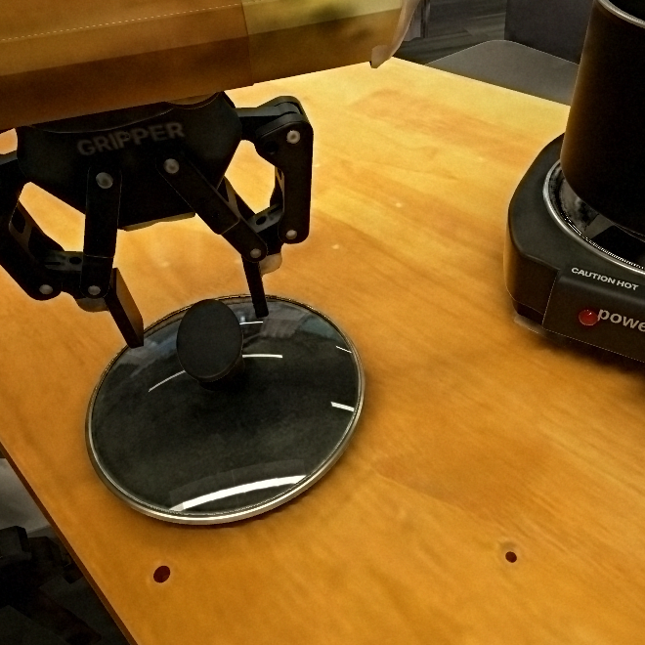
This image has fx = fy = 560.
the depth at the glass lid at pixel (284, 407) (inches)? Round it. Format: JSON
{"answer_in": 12}

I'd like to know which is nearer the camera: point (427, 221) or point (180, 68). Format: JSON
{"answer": "point (180, 68)"}

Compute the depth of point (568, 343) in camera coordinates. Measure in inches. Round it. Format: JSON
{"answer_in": 14}

